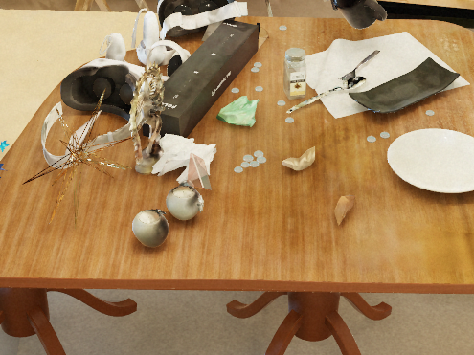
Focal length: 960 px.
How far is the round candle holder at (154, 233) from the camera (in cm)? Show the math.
Real size ≈ 6.3 cm
Opposite edges: (132, 227), (168, 227)
Size in the image = 168 − 132 = 36 px
Distance from the camera = focal length × real size ÷ size in the image = 960 × 6.3 ÷ 36 = 168.0 cm
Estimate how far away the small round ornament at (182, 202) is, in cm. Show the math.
Real size ≈ 6.3 cm
Opposite edges: (169, 211), (199, 193)
Size in the image = √((199 − 169)² + (211 − 193)²) = 35 px
Distance from the camera = focal length × real size ÷ size in the image = 960 × 6.3 ÷ 35 = 172.8 cm
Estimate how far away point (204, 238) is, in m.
1.741
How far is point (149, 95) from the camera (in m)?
1.827
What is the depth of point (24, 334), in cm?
235.1
